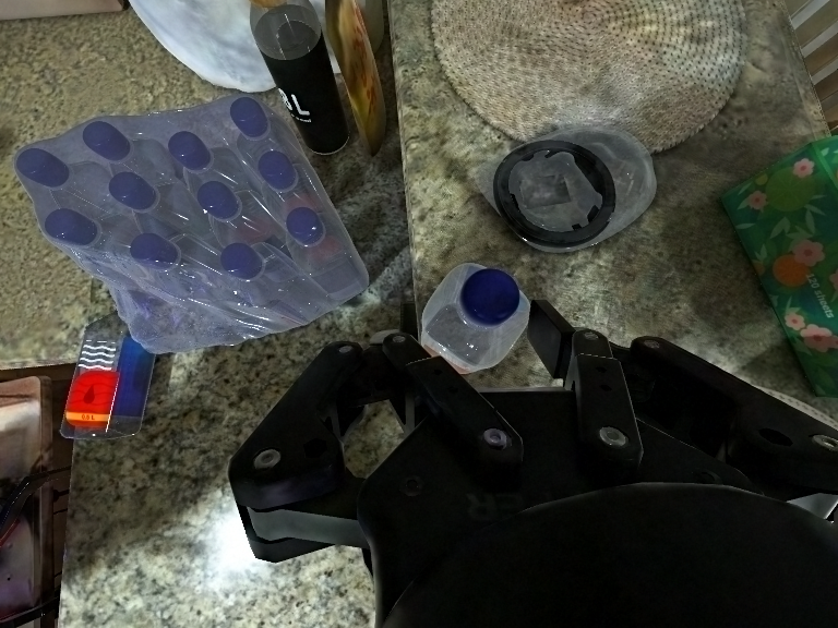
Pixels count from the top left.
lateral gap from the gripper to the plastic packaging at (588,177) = Right: 0.16 meters
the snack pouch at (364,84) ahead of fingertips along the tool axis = 0.35 meters
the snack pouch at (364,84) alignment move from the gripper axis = Left: 0.08 meters; up: 0.16 meters
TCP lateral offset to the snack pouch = Left: 0.08 meters
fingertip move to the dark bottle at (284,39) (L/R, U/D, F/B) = Left: 0.15 meters; up: 0.18 meters; forward: 0.28 meters
